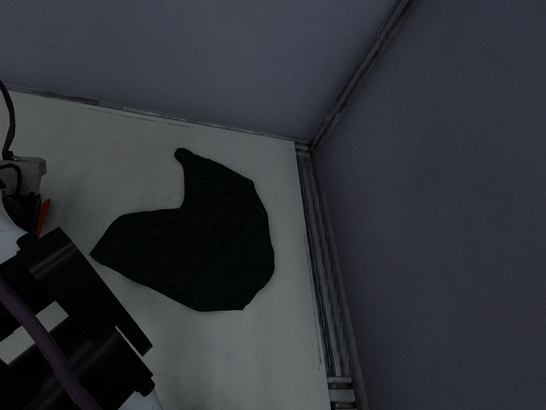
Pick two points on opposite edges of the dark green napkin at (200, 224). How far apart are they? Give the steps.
Actual size ≈ 33.9 cm
Edges: (164, 295), (230, 169)
Apparent size = sqrt((230 - 164)^2 + (295 - 169)^2) = 142 px
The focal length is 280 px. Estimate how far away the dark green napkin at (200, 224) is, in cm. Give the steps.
Distance = focal length * actual size / apparent size = 280 * 33.9 / 142 = 66.8 cm
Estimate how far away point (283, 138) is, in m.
0.894
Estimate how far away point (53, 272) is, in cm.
16.4
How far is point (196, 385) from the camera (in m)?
0.468
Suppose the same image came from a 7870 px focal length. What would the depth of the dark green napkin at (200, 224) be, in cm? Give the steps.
Distance = focal length * actual size / apparent size = 7870 * 33.9 / 142 = 1878.8 cm
